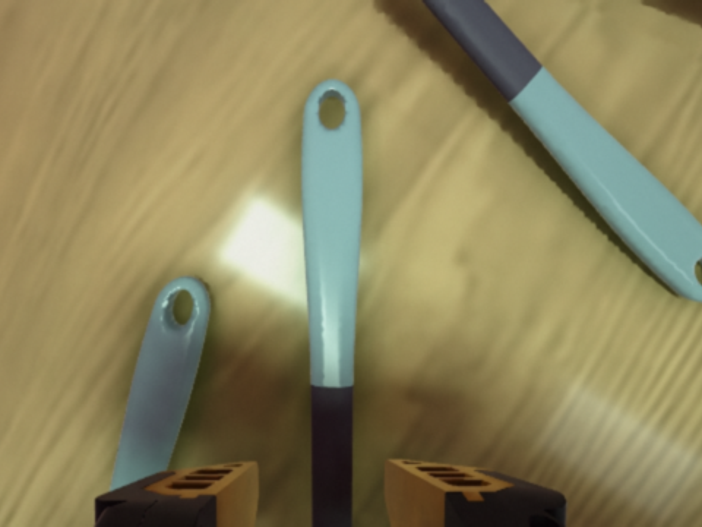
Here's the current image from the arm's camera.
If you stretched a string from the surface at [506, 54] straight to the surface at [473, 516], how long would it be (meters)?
Approximately 0.134 m.
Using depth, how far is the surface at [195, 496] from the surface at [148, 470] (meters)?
0.083 m or so.
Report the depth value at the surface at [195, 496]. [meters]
The depth is 0.088 m.
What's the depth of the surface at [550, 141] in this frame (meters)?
About 0.157 m from the camera.
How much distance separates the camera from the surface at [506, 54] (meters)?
Somewhere near 0.146 m.
